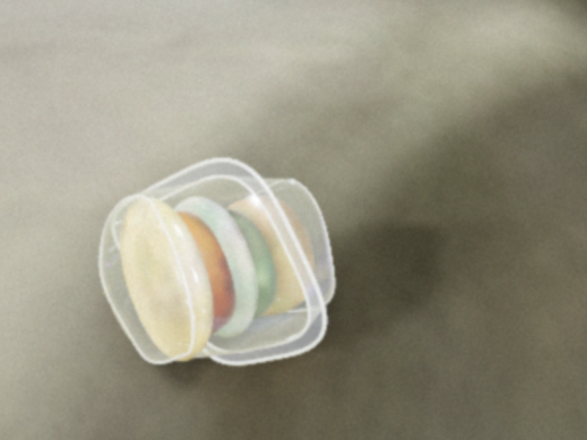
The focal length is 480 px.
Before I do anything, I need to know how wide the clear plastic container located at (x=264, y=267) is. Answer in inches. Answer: about 1.5 in
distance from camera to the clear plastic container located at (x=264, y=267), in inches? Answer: about 2.9 in
